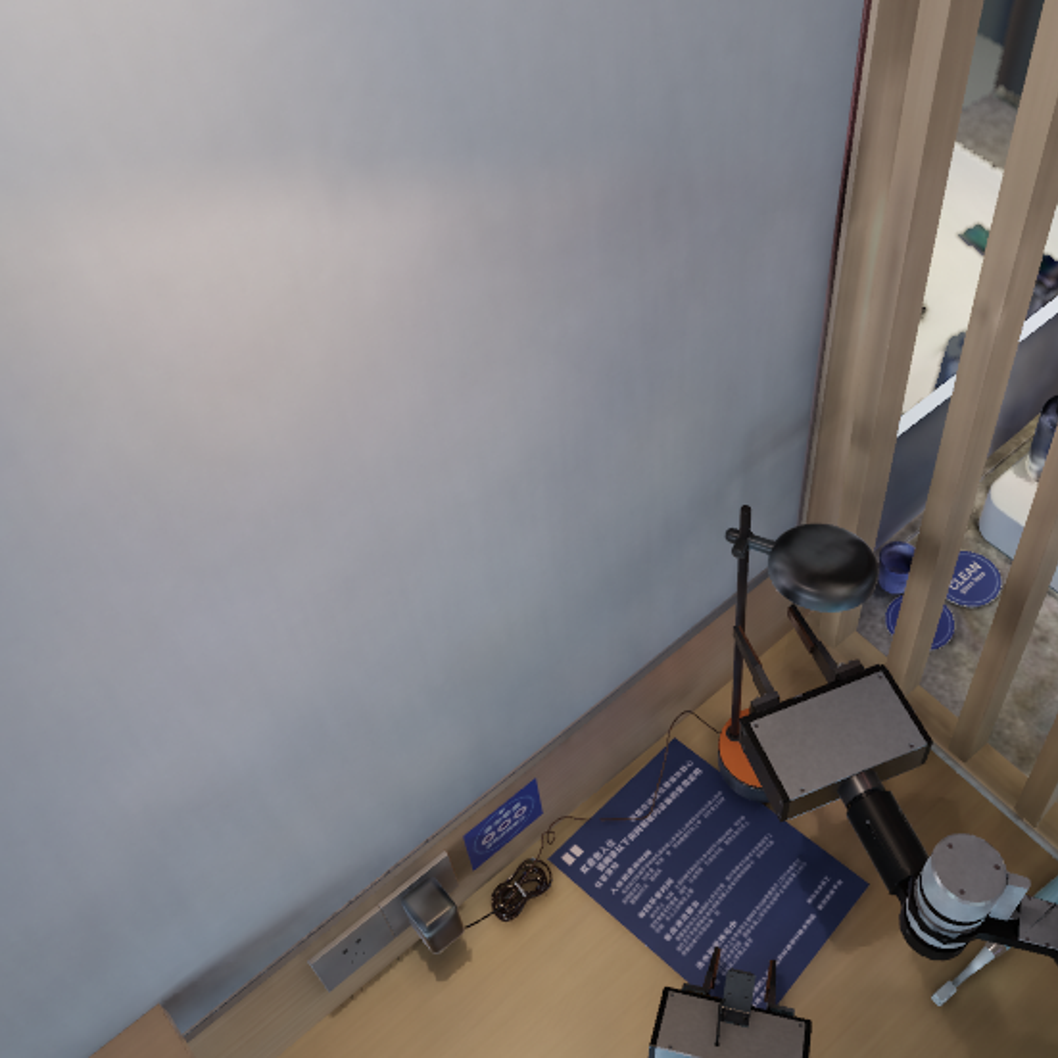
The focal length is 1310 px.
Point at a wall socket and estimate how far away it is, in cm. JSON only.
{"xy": [390, 922], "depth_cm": 133.2}
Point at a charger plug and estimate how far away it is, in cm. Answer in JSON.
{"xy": [429, 913], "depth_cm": 129.5}
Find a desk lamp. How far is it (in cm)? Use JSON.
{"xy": [836, 559], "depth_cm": 117.5}
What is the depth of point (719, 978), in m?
1.374
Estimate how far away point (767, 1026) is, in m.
1.227
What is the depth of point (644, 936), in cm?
140.7
